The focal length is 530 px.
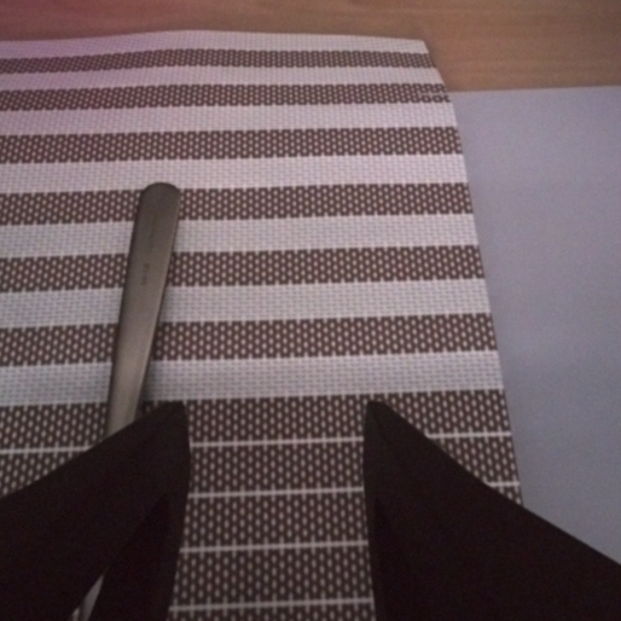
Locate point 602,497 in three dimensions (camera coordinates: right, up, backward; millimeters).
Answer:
(76, -49, -138)

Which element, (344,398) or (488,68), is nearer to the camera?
(344,398)

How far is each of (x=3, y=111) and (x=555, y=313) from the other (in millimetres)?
191

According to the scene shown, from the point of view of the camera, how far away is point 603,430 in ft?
0.474

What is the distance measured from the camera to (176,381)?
0.146 metres

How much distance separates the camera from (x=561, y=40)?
22.6 cm

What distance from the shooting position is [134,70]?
19.3 cm

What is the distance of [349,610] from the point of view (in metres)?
0.126

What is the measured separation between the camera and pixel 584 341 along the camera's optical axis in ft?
0.506

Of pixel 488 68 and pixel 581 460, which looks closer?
pixel 581 460

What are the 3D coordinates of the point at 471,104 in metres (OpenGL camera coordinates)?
(0.056, 0.071, -0.187)

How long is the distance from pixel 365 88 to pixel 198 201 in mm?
73

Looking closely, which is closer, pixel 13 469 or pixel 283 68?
pixel 13 469

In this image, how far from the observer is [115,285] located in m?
0.156

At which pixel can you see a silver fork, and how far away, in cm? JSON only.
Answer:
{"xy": [134, 325], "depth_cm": 14.7}

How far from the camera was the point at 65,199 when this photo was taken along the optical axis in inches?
6.58

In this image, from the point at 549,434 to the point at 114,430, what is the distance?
11.5 cm

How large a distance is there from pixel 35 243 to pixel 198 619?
11.6 centimetres
